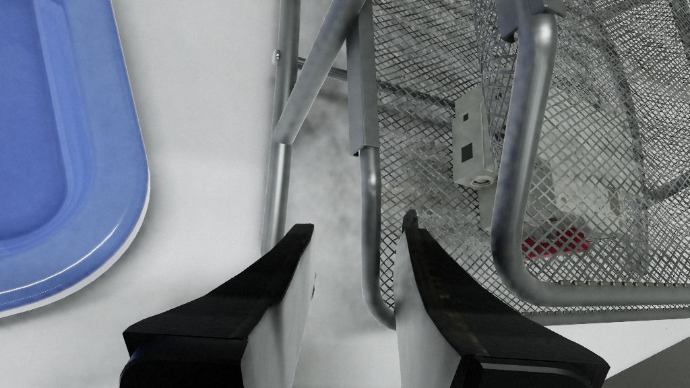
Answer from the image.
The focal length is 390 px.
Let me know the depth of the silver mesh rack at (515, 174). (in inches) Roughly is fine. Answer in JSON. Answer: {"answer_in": 3}
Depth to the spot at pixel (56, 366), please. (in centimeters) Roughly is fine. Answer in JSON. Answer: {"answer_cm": 13}
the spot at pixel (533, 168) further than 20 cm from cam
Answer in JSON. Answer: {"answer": false}
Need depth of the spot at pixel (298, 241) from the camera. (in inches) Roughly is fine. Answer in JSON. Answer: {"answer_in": 4}
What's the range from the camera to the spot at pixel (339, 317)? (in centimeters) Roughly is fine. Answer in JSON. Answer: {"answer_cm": 18}
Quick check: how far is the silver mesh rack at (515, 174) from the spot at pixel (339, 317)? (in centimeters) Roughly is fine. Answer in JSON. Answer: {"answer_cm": 13}
